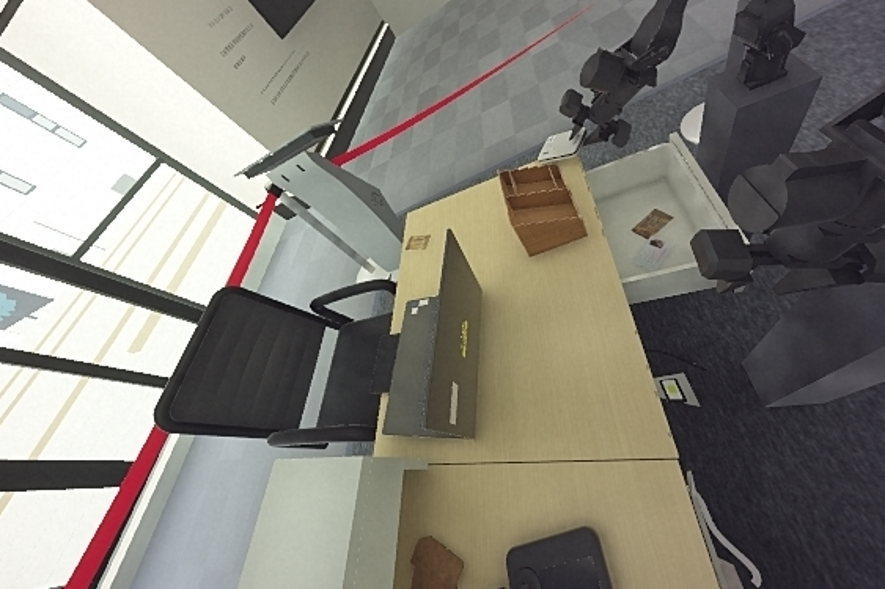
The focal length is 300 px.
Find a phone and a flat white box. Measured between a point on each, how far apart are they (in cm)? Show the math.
Phone: pixel (387, 365), depth ≈ 75.4 cm
Flat white box: pixel (554, 146), depth ≈ 82.9 cm
Difference in the image plane ≈ 73.1 cm
Depth difference = 82.9 - 75.4 = 7.5 cm
Distance = √(difference in the image plane² + depth difference²) = √(73.1² + 7.5²) = 73.5 cm
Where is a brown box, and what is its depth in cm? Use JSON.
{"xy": [530, 195], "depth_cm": 68.8}
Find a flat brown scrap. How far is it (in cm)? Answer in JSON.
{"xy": [436, 556], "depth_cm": 50.7}
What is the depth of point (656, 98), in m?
1.740
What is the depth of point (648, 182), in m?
0.827
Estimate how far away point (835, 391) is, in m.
0.740
